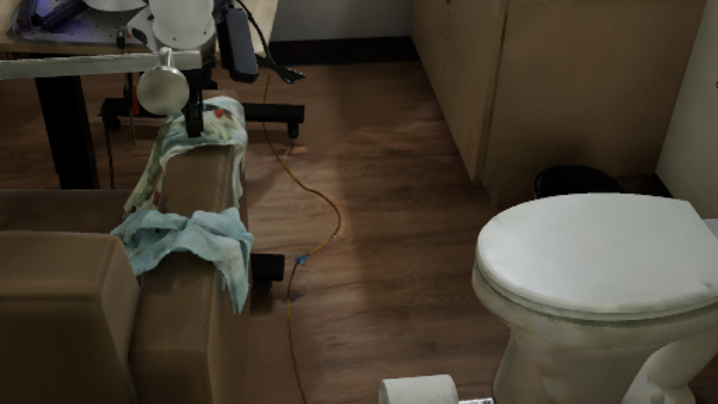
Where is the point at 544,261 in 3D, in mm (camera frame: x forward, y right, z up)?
(1603, 364, -117)

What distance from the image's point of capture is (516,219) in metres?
1.708

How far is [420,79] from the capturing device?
10.218 ft

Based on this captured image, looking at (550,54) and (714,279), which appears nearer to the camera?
(714,279)

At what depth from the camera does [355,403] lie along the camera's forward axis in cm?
189.3

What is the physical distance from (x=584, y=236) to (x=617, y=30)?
2.470 feet

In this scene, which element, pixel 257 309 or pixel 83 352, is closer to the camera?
pixel 83 352

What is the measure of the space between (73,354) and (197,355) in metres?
0.157

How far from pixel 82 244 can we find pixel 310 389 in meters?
1.023

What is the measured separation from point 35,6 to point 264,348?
0.945m

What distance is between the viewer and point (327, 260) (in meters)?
2.283

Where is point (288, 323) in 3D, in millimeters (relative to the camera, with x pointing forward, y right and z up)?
(2079, -180, -308)

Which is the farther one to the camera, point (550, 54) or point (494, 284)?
point (550, 54)

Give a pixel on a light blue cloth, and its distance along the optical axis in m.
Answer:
(222,247), 1.204 m

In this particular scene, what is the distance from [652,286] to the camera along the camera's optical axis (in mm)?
1556

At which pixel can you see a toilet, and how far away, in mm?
(565, 237), 1662 mm

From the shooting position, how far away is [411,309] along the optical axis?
2139mm

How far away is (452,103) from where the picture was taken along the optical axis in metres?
2.599

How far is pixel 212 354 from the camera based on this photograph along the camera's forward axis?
1.145 metres
